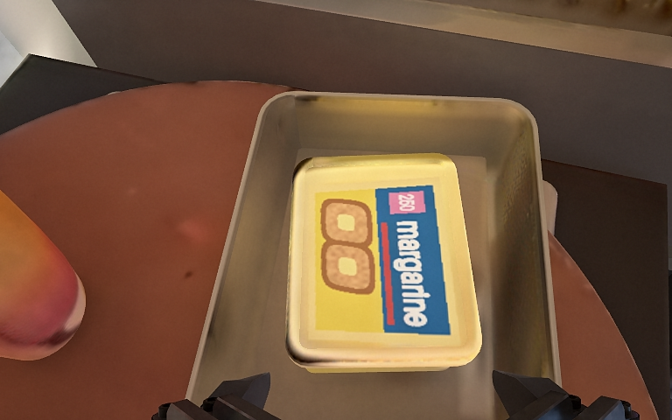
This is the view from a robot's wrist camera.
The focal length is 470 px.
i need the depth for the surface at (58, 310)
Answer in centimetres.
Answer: 28.1 centimetres
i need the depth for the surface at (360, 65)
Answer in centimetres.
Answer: 37.1 centimetres
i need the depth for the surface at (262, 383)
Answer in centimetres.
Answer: 20.0 centimetres
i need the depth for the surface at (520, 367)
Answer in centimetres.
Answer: 27.1 centimetres
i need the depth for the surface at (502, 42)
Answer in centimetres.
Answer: 31.4 centimetres
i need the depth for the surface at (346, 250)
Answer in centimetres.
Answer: 27.0 centimetres
